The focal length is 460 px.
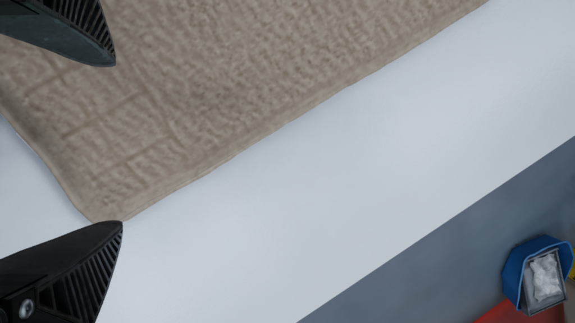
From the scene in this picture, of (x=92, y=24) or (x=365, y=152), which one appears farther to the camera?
(x=365, y=152)

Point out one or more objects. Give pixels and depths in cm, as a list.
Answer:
- blue bin (533, 246): 179.8 cm

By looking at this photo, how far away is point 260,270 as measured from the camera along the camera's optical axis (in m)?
0.332

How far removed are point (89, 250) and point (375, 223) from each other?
0.804ft

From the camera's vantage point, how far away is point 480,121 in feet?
1.167

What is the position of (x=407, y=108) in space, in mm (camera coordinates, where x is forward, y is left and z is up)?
(324, -85, 38)

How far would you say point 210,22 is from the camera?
245 mm

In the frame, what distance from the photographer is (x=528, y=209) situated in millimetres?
1763

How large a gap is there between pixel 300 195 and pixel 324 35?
0.361 feet

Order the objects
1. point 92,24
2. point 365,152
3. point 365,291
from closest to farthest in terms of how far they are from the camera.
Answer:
1. point 92,24
2. point 365,152
3. point 365,291

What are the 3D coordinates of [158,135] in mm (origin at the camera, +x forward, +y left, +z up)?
(258, 73, 15)

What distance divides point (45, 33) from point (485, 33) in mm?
285

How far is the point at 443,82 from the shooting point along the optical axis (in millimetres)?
327

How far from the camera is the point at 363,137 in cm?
31.9

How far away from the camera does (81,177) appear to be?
0.250 meters

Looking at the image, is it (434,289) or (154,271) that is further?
(434,289)

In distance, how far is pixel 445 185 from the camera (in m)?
0.369

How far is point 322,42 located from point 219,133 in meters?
0.083
